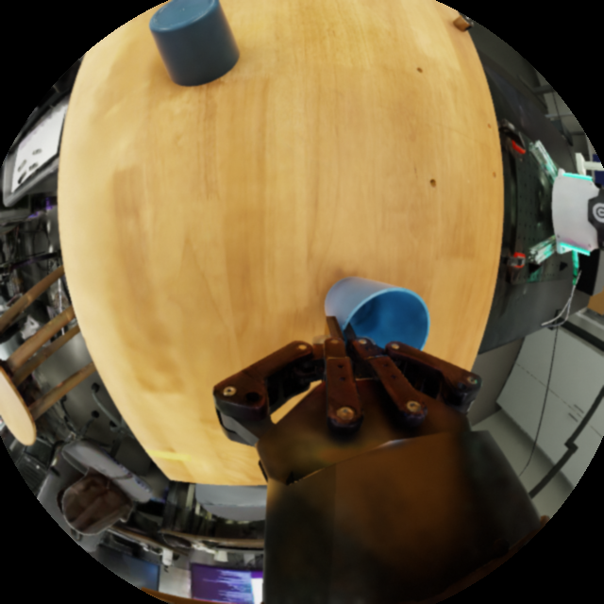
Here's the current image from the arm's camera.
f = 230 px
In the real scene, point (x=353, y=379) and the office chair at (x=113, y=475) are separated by 1394 mm, point to point.
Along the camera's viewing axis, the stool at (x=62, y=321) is 387 mm out.
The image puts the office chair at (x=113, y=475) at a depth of 620 mm.
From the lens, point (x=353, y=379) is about 86 mm away.
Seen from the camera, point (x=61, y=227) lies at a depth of 151 mm.
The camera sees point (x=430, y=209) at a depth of 210 mm.
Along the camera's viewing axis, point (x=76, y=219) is 154 mm out.
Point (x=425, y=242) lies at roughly 222 mm from the camera.
